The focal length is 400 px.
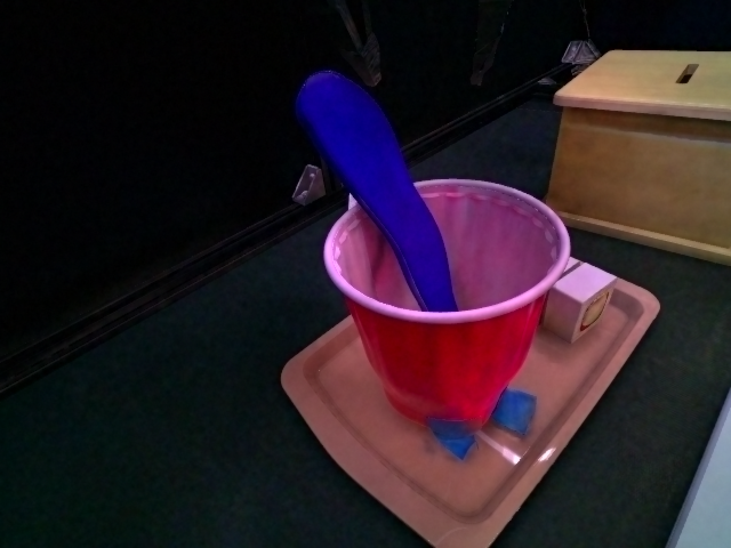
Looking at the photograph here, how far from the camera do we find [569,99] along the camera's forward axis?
30.2cm

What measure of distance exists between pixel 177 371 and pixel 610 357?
0.276m

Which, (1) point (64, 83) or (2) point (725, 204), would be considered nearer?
(1) point (64, 83)

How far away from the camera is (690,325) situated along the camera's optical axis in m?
0.259

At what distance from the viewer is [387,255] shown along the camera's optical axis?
0.719 ft

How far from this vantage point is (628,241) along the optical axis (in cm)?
33.3

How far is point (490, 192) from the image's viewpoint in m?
0.197

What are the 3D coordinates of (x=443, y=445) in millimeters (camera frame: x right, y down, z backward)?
(41, 91, -213)

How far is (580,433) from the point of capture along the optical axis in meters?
0.213

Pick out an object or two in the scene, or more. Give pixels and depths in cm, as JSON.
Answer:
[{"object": "red cup", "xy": [515, 230], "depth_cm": 19.2}, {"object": "blue utensil", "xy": [346, 112], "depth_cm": 17.6}]

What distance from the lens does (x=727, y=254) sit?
0.294m

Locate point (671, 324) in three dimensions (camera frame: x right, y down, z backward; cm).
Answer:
(19.8, 3.3, -26.2)

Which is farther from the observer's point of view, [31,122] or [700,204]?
[700,204]

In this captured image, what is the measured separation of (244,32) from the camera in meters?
0.321

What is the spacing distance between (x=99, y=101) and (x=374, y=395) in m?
0.266

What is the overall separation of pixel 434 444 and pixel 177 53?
1.035ft

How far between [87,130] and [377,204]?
222mm

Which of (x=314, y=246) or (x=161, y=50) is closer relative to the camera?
(x=161, y=50)
